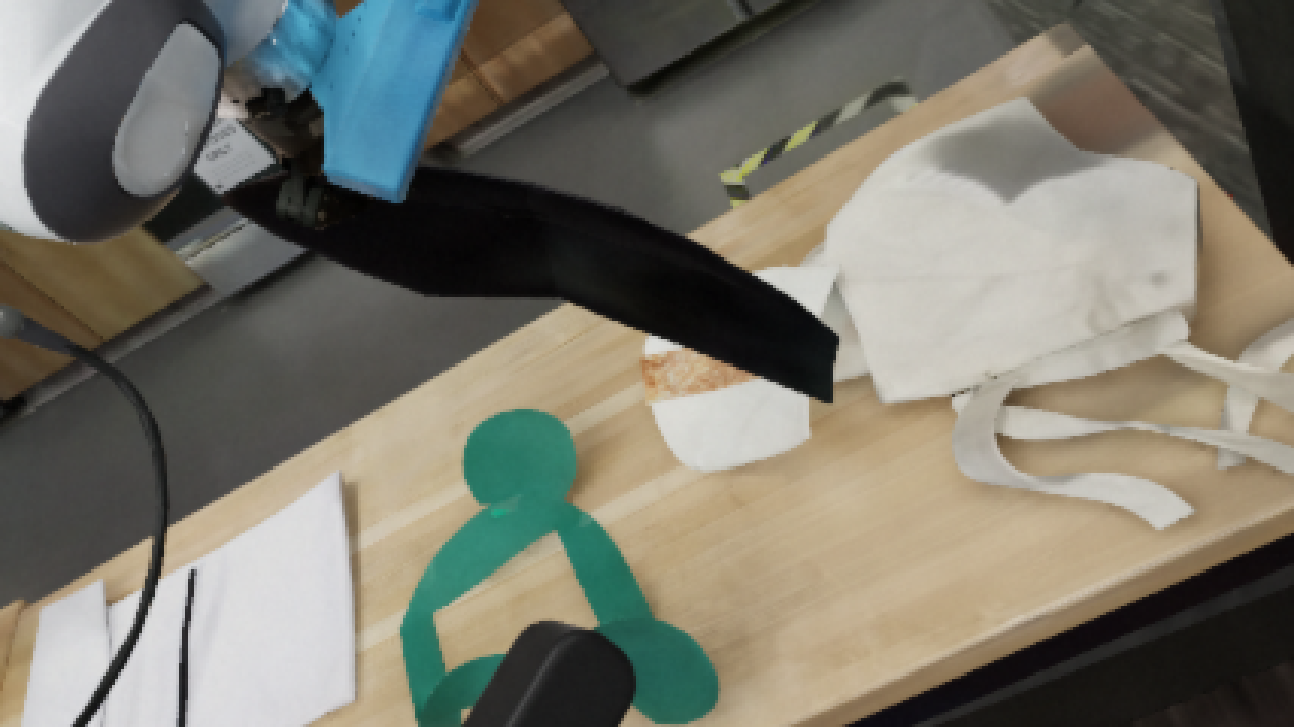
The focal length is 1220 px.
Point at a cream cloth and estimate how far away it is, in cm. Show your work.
Position in the image: (998, 201)
Edges: (869, 175), (1282, 472)
Size in pixels = √((1282 − 869)² + (472 − 175)²) = 509 px
True size ≈ 44.0 cm
Distance = focal length × true size ÷ size in pixels = 1220 × 44.0 ÷ 509 = 105.5 cm
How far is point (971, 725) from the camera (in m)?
1.918
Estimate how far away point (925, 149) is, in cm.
119.2
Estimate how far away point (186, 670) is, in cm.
138.3
